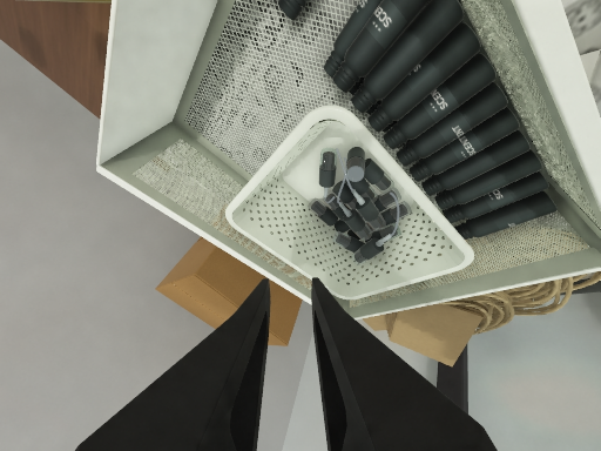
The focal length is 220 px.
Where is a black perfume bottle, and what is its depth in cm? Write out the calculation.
Pixel: (514, 216)
Edges: (501, 206), (509, 227)
Size in pixels = √((509 − 501)² + (227 − 206)²) = 22 px
Actual size ≈ 2.2 cm
Depth = focal length × actual size ÷ size in pixels = 220 × 2.2 ÷ 22 = 22.0 cm
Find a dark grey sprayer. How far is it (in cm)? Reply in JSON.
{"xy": [349, 217], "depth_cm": 27.5}
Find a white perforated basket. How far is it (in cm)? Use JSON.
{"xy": [329, 128], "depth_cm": 24.0}
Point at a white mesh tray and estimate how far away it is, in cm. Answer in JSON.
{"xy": [144, 109], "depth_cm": 20.5}
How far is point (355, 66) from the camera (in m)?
0.165
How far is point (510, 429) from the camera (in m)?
0.445
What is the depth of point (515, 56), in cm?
11.5
